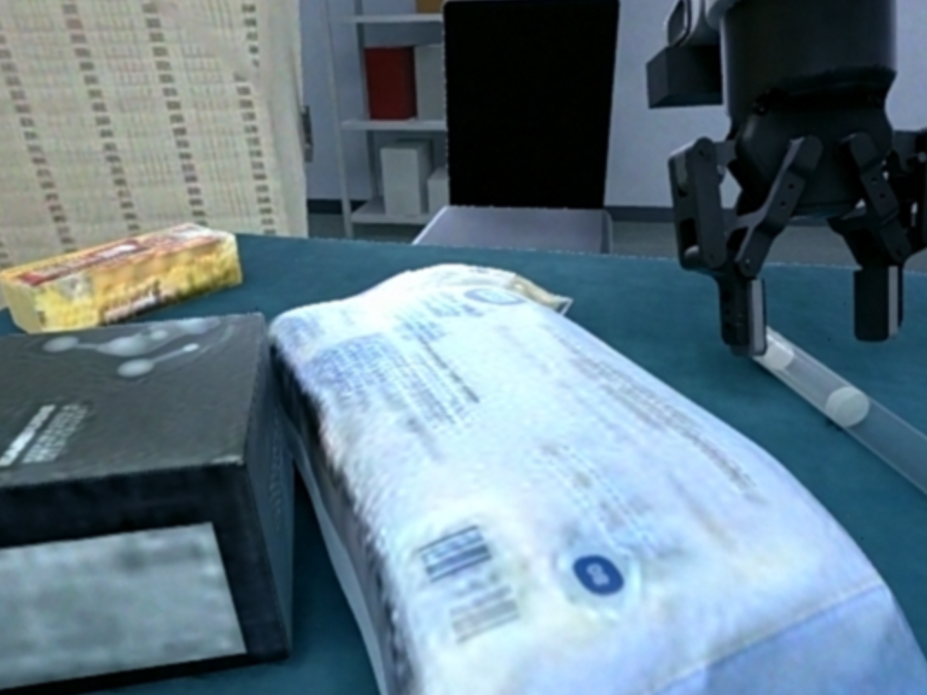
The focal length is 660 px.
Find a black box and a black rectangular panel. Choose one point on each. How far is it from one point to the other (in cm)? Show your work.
Black box: pixel (90, 524), depth ≈ 17.5 cm
Black rectangular panel: pixel (557, 94), depth ≈ 154.3 cm
Gap in the image plane ≈ 81.4 cm
Depth gap = 154.3 - 17.5 = 136.8 cm
Distance = √(gap in the image plane² + depth gap²) = √(81.4² + 136.8²) = 159.2 cm
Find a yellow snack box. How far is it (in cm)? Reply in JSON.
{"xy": [184, 263], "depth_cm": 48.1}
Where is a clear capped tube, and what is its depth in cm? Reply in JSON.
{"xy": [818, 384], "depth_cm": 33.2}
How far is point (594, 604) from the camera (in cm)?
13.1
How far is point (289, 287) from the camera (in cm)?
51.3
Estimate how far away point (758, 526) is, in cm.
14.9
